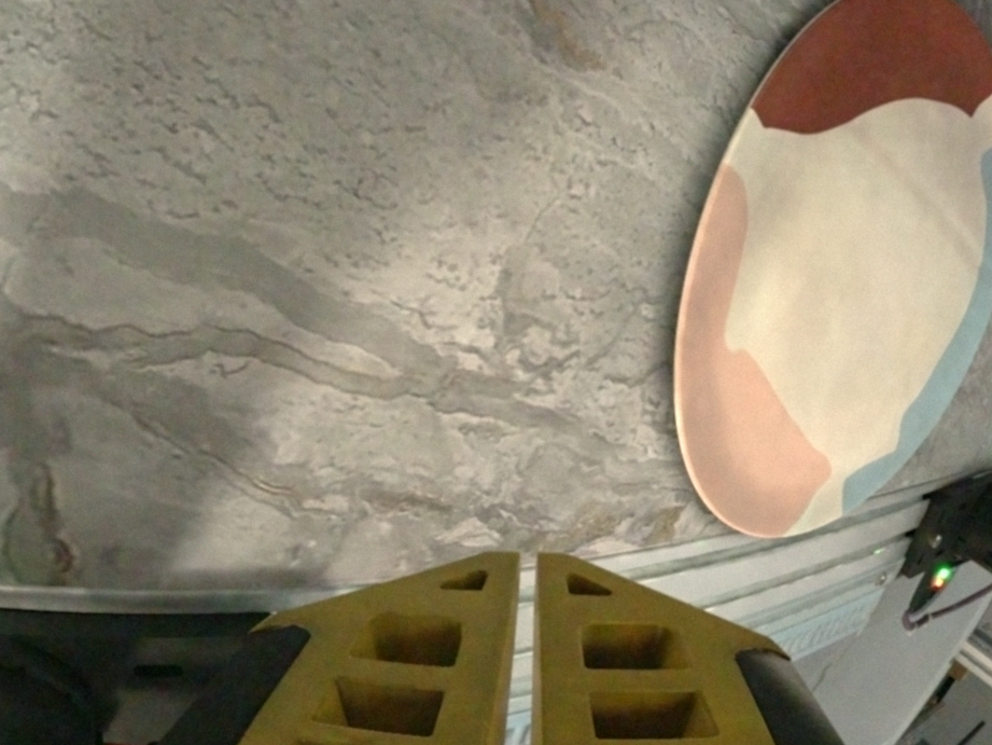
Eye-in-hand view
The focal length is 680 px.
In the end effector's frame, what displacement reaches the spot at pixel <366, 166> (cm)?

left: 4, then up: 4, then forward: 9

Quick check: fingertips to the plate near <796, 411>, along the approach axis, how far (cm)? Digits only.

16

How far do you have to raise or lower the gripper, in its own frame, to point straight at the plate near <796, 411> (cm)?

down: 7

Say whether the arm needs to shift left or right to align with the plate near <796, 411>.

right

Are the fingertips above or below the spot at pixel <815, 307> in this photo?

below

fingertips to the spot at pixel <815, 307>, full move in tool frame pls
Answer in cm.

right: 11, then down: 3, then forward: 16

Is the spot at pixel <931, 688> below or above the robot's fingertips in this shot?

below

